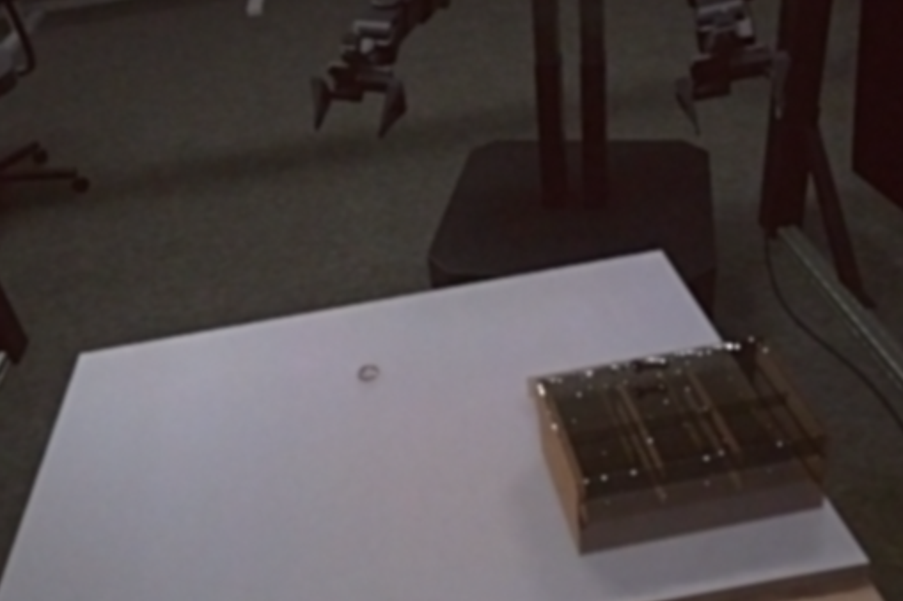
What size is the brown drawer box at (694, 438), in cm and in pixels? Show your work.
Actual size ≈ 25.0 cm
Opposite edges: (548, 468), (821, 413)
Size in the image = √((821 − 548)² + (468 − 413)²) = 278 px
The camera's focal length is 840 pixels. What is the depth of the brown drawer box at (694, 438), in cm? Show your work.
Distance = focal length × actual size ÷ size in the image = 840 × 25.0 ÷ 278 = 75.5 cm
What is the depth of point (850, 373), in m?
1.713
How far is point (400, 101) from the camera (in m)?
1.292
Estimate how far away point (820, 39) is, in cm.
184.0
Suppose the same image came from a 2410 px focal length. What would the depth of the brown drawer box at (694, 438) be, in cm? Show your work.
Distance = focal length × actual size ÷ size in the image = 2410 × 25.0 ÷ 278 = 216.7 cm
